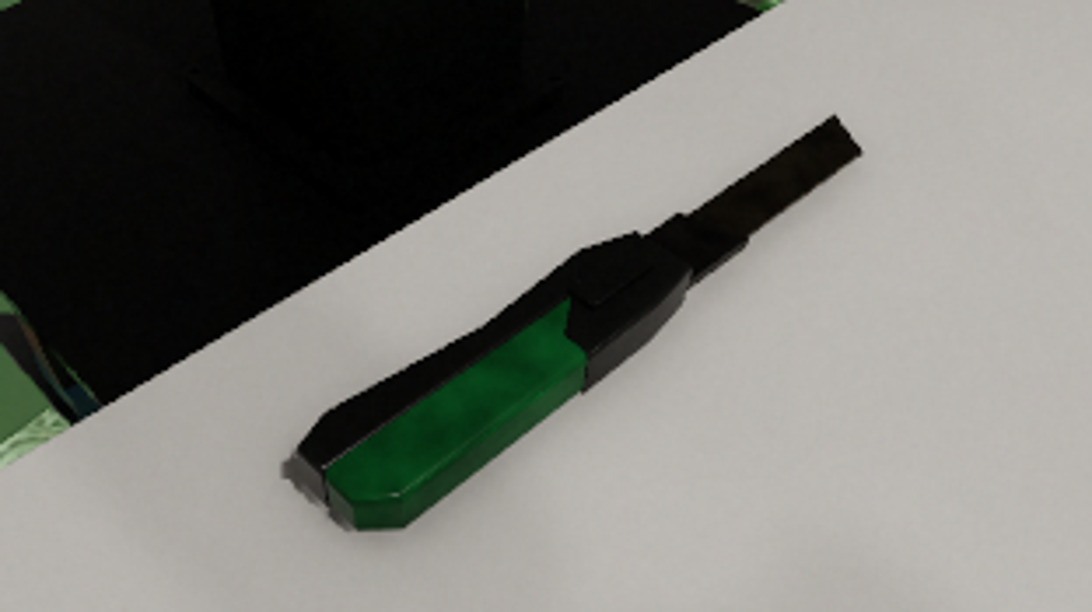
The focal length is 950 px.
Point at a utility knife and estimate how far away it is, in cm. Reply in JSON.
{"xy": [369, 459], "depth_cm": 28.1}
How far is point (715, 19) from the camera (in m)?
0.66
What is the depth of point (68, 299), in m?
0.50
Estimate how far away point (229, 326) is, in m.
0.48
